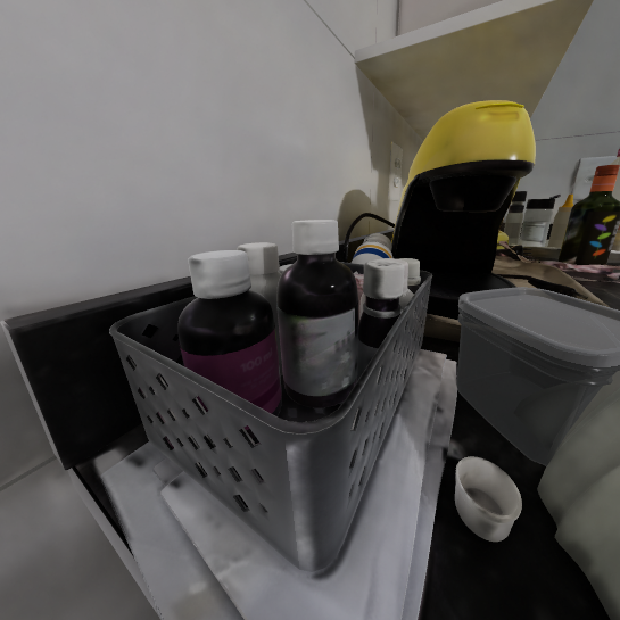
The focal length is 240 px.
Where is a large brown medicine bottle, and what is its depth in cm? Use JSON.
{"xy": [310, 377], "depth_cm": 14.8}
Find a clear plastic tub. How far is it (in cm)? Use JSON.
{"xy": [519, 380], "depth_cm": 13.1}
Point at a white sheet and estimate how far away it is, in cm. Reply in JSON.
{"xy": [302, 598], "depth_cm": 8.1}
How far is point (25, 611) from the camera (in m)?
0.14
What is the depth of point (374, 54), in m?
0.34
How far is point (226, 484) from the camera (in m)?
0.10
